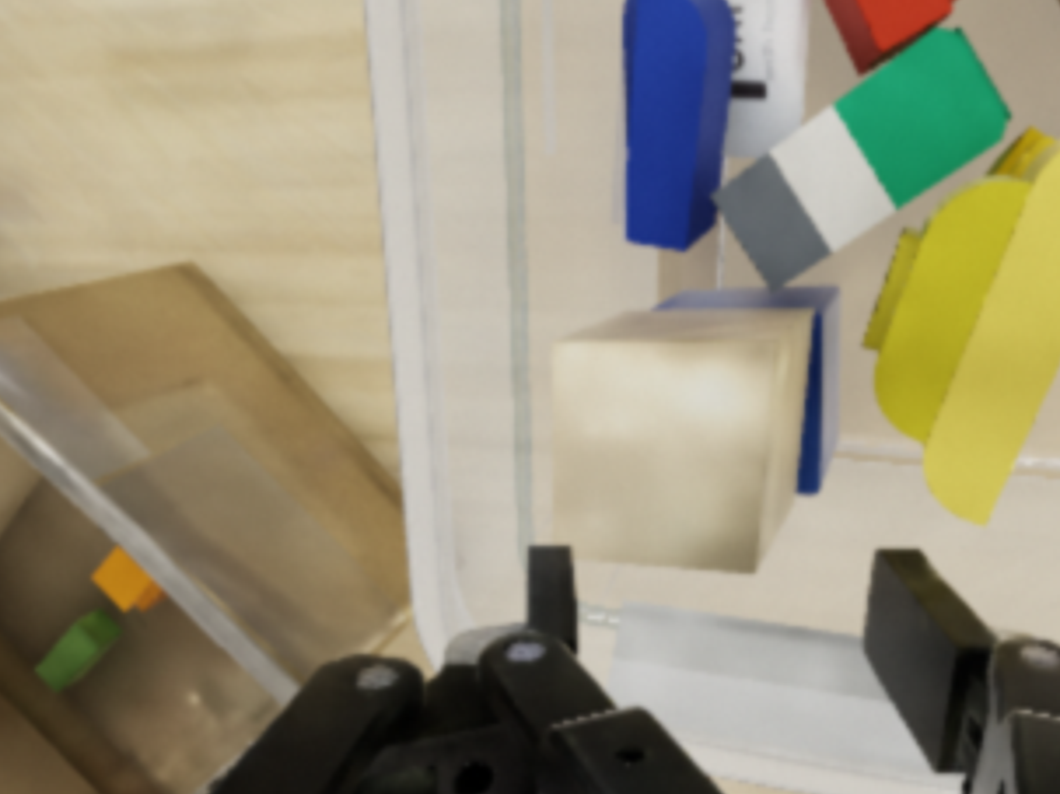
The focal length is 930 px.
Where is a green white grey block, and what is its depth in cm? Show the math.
Position in the image: (921, 89)
Edge pixels: (829, 105), (898, 209)
Span in pixels = sqrt((898 - 829)^2 + (209 - 105)^2) = 125 px
Real span ≈ 3.2 cm
Distance from the camera = focal length * real span / span in pixels = 930 * 3.2 / 125 = 23.8 cm
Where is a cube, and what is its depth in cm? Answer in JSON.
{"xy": [673, 452], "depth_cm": 21.3}
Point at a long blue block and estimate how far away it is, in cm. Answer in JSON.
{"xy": [669, 211], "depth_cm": 25.6}
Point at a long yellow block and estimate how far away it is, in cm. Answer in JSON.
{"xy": [967, 379], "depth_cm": 22.3}
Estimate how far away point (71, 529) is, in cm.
42.0
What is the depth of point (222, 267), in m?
0.35
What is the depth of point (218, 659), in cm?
42.0
